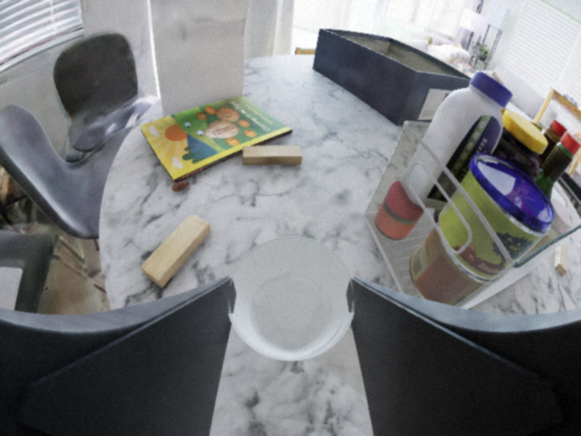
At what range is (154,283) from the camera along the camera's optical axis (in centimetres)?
21.5

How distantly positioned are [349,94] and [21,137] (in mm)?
830

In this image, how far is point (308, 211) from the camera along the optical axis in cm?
29.3

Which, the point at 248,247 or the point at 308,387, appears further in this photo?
the point at 248,247

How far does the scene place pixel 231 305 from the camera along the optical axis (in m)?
0.097

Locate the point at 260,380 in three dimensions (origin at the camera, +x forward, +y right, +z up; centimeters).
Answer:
(17.6, -2.2, -12.3)

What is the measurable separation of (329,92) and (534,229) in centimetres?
48.8

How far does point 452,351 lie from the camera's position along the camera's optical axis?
0.033 metres

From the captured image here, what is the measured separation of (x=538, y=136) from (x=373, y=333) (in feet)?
0.849

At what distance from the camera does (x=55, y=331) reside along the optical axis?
20 millimetres

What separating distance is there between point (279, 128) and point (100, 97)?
45.49 inches

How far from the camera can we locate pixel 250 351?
0.624 ft

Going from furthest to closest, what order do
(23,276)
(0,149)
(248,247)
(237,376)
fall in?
(23,276)
(0,149)
(248,247)
(237,376)

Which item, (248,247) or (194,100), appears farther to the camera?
(194,100)

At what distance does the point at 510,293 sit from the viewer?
0.803ft

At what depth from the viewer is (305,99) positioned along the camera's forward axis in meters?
0.483

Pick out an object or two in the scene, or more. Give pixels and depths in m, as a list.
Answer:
- clear plastic bin (411, 249): 0.214 m
- book (179, 146): 0.327 m
- measuring spoon (285, 268): 0.139 m

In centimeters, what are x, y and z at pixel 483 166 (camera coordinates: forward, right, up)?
(16.8, 15.1, 4.0)
